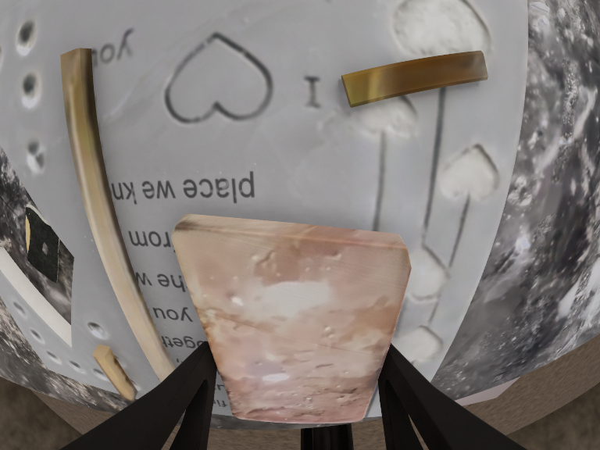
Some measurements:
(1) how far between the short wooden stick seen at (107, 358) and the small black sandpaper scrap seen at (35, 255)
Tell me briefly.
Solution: roughly 70mm
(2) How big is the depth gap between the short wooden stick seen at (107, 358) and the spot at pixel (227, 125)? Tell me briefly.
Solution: It's 44mm farther away.
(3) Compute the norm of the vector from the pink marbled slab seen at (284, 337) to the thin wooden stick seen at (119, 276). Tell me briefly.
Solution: My estimate is 65mm.
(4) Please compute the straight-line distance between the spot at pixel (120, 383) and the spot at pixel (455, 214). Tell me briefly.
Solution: Roughly 190mm in a straight line.
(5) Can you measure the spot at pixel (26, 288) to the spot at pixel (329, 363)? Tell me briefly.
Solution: Best guess: 184mm.
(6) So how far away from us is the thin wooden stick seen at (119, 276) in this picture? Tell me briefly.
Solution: 93mm.
